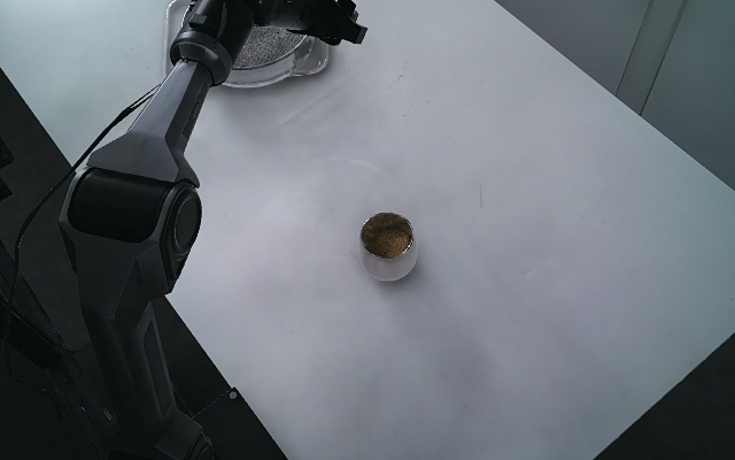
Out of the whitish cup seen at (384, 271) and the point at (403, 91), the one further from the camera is the point at (403, 91).
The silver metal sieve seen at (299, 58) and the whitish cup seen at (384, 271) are 39.3 cm apart.
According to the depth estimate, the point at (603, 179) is 106.4 cm from the camera.
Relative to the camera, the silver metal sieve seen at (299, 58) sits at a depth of 115.9 cm.
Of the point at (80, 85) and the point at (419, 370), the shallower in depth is the point at (419, 370).
